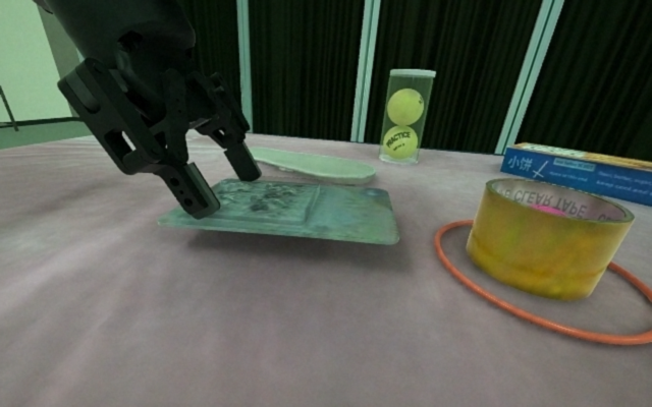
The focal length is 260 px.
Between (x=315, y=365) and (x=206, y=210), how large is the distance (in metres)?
0.125

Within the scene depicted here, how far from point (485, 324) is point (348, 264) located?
3.68 inches

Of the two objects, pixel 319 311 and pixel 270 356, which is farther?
pixel 319 311

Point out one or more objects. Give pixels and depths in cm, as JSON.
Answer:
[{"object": "orange ring", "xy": [626, 339], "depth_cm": 14.5}, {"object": "insole", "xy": [310, 169], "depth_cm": 39.5}, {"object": "clear cylindrical container", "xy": [413, 104], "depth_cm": 45.0}]

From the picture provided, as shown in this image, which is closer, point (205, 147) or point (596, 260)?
point (596, 260)

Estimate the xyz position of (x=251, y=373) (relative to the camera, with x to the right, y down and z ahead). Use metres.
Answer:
(-0.035, 0.079, 0.121)

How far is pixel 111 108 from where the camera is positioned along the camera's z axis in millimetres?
140

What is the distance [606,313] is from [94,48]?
1.192 ft

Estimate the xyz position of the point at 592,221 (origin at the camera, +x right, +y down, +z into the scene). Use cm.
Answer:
(15.8, 1.1, 15.4)

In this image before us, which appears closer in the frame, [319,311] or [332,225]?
[319,311]

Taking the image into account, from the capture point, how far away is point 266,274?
0.608ft

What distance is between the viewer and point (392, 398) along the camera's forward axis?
114 mm

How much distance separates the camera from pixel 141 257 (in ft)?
0.637

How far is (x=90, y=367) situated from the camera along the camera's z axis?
0.391 ft

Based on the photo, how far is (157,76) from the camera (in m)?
0.177

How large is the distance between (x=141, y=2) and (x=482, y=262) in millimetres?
291

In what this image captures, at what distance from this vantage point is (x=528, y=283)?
0.179 metres

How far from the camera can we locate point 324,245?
0.732 feet
